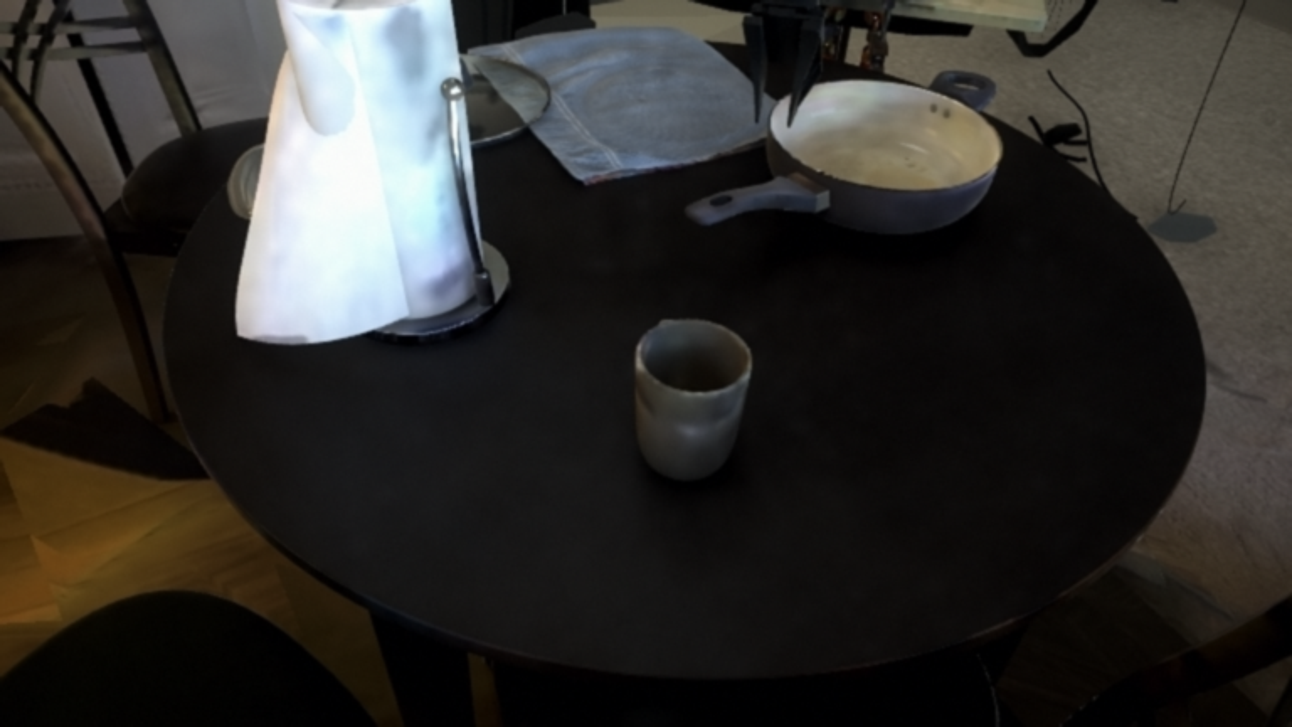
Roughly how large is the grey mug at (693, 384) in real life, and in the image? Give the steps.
Real size ≈ 12.5 cm
Opposite edges: (693, 319), (693, 479)
Size in the image = 479 - 319 = 160 px
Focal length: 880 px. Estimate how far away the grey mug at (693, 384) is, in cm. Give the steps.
Depth = focal length * real size / size in the image = 880 * 12.5 / 160 = 68.8 cm
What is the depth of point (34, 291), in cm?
203.8
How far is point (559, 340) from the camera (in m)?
0.826
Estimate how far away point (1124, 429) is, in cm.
76.3
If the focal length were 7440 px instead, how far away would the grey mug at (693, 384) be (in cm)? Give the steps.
Depth = focal length * real size / size in the image = 7440 * 12.5 / 160 = 581.2 cm
